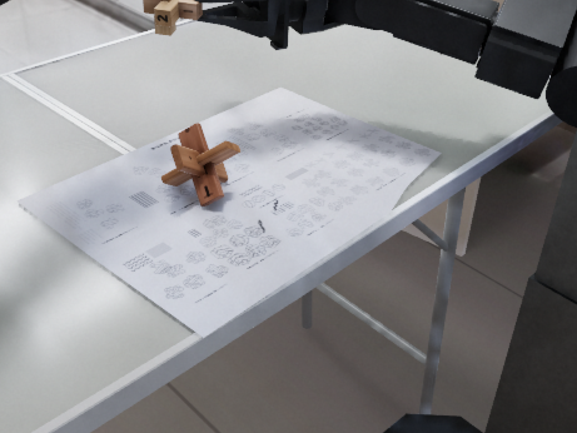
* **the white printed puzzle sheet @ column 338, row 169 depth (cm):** 87.3
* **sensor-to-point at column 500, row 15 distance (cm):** 79.6
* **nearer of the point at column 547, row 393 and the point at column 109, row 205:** point at column 547, row 393
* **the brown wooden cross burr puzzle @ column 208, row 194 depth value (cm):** 79.2
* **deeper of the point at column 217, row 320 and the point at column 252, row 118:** point at column 252, row 118
